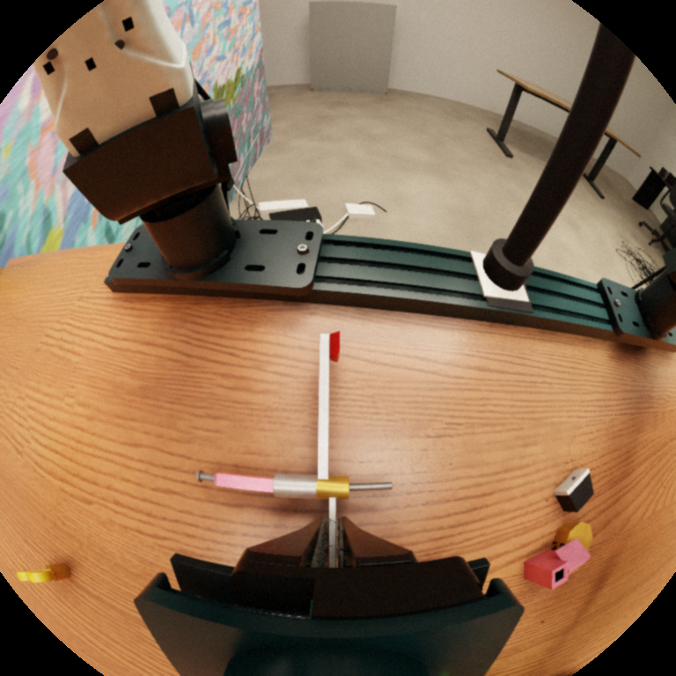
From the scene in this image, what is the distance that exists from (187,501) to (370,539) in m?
0.138

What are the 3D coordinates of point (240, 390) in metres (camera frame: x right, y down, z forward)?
(-0.069, 0.037, 0.190)

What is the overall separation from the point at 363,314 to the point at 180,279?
0.148 m

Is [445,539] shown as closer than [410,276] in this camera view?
Yes

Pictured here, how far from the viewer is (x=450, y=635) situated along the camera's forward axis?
0.036 m

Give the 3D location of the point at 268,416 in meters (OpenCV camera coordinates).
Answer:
(-0.047, 0.053, 0.182)

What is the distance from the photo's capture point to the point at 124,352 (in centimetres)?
19.9

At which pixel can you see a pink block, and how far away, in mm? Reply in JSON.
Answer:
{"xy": [541, 567], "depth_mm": 111}

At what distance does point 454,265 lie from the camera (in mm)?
218

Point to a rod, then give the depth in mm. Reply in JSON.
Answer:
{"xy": [289, 484], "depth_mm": 136}

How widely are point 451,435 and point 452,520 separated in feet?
0.199

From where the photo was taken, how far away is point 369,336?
0.689 feet

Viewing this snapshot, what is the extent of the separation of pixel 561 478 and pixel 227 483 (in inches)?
9.62

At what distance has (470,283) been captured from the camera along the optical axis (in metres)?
0.209

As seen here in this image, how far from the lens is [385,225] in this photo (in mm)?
1308

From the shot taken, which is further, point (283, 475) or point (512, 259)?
point (512, 259)

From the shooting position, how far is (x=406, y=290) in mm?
204

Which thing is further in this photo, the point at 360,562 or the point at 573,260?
the point at 573,260

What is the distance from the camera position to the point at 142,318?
21.4 cm
